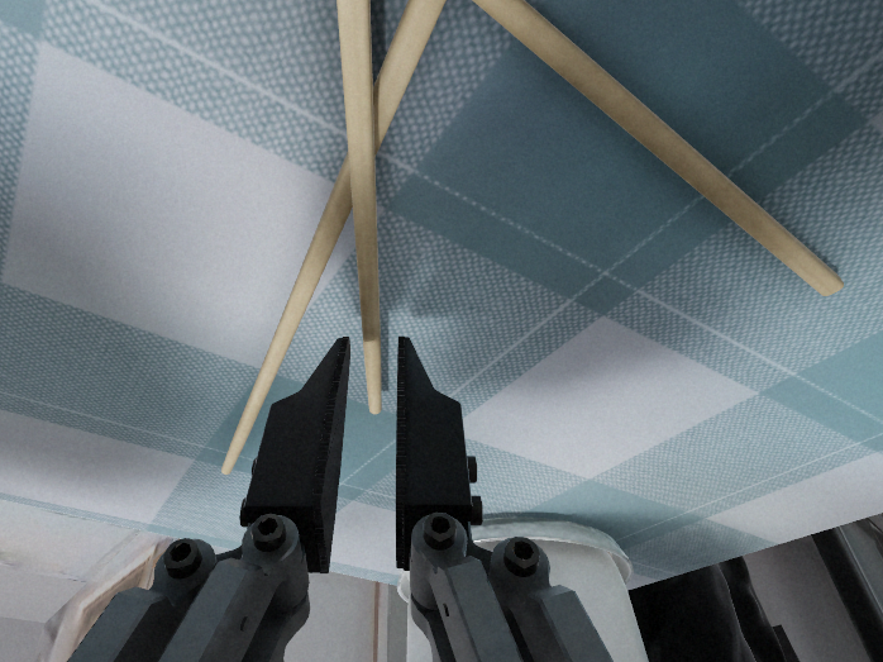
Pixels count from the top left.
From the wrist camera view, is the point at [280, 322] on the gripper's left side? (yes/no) yes
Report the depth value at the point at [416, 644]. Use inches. 10.4 inches
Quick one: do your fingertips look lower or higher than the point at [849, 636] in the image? higher
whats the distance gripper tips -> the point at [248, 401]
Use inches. 2.4 inches
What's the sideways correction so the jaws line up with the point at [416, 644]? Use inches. 0.6 inches to the right
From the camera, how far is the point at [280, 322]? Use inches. 6.4 inches
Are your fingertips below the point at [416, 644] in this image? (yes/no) no
